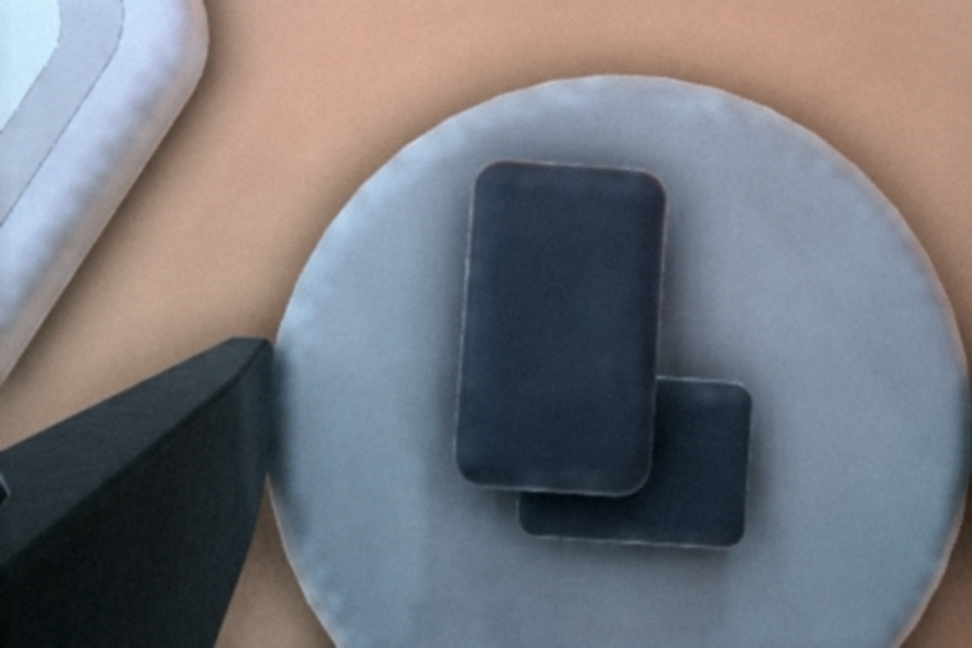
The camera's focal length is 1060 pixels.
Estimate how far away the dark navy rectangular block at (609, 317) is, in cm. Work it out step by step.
Physical span ≈ 3.5 cm
Edges: (596, 541), (619, 167)
Span in pixels = √((619 - 596)² + (541 - 167)²) = 375 px
Depth = focal length · physical span / span in pixels = 1060 · 3.5 / 375 = 9.9 cm
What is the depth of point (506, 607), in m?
0.10
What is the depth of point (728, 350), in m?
0.11
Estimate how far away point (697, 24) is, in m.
0.12
